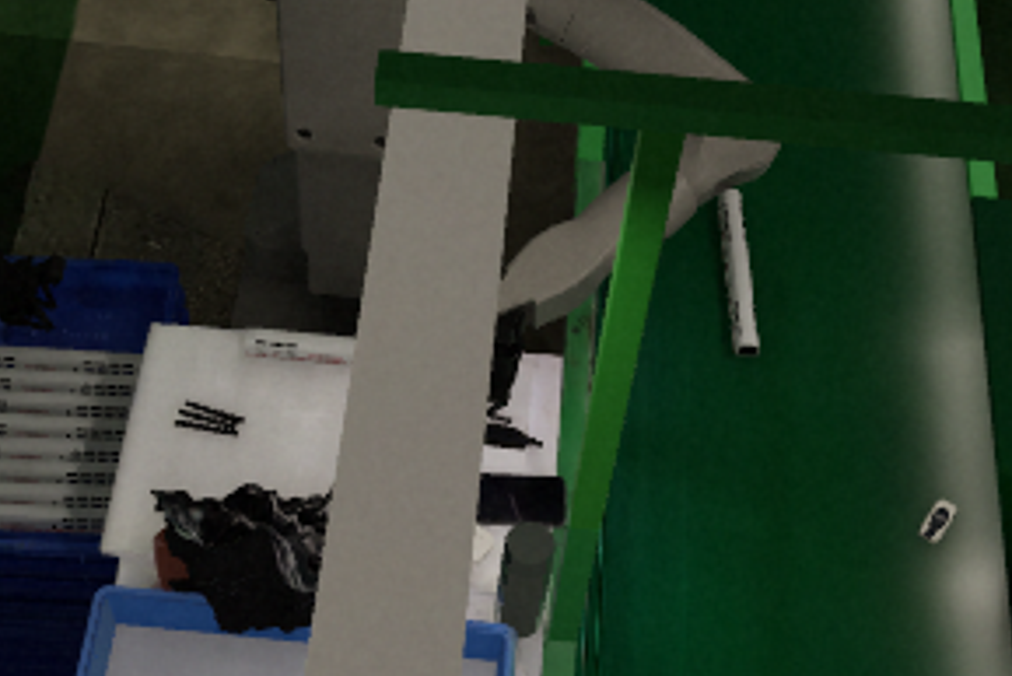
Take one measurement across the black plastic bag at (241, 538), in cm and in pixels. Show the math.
True span ≈ 19.0 cm
Endpoints: (241, 487), (241, 633)
Span in pixels = 633 - 487 = 146 px
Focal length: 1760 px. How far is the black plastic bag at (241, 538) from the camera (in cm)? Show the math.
Depth = focal length × true span / span in pixels = 1760 × 19.0 / 146 = 229.0 cm
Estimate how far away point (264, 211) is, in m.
3.362
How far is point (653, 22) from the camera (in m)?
2.474
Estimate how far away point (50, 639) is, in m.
3.022
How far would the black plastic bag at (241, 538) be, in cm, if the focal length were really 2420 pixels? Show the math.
Depth = focal length × true span / span in pixels = 2420 × 19.0 / 146 = 314.9 cm
